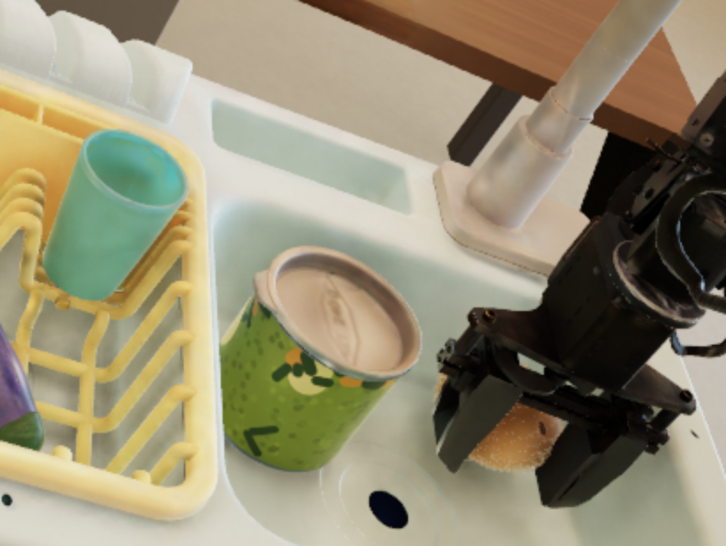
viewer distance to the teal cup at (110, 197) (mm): 501
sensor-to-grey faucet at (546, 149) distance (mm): 625
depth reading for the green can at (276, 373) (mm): 538
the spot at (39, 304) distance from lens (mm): 527
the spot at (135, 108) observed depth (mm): 578
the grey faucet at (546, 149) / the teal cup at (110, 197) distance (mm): 205
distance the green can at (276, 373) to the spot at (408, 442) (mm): 101
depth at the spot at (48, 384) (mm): 530
